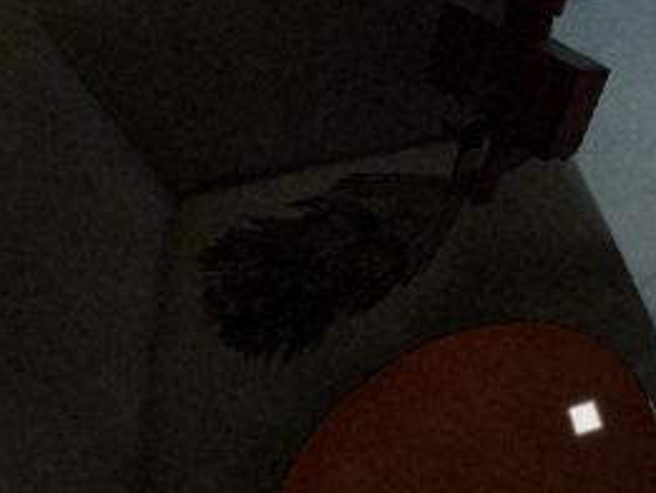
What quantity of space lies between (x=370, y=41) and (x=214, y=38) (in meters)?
0.20

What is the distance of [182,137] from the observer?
0.80 metres

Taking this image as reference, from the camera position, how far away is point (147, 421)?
66.2 cm

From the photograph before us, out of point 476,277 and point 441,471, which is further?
point 476,277

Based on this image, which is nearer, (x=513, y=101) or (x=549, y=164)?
(x=513, y=101)

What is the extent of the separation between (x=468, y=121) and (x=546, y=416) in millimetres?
250

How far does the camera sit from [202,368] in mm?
687

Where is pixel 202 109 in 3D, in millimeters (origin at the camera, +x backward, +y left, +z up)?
(-759, 176, 179)

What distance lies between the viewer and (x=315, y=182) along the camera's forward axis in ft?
2.68

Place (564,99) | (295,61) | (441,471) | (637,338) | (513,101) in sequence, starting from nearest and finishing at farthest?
(564,99) → (513,101) → (441,471) → (637,338) → (295,61)

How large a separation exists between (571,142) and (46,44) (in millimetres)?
633

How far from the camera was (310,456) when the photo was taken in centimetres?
47.8

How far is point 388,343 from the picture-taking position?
0.64 m

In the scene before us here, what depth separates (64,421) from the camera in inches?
21.11

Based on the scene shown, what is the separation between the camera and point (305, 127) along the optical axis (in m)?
0.79

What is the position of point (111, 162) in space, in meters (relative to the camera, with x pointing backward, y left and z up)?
(-0.745, 0.299, 0.102)

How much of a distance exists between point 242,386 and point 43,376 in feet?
0.75
